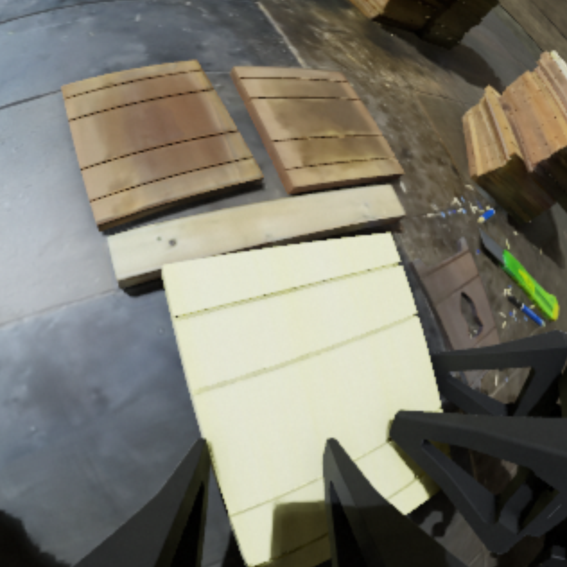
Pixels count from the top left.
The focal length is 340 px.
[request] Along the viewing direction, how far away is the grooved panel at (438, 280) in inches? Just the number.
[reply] 10.4
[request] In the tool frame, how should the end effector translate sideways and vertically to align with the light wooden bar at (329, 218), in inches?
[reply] 1.8 to the right, 1.8 up
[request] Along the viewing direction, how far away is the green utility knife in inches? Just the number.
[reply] 12.5
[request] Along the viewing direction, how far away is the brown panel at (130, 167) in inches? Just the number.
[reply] 7.7
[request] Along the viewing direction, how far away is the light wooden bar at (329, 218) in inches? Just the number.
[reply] 8.9
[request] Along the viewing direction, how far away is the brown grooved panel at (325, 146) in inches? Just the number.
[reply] 10.0
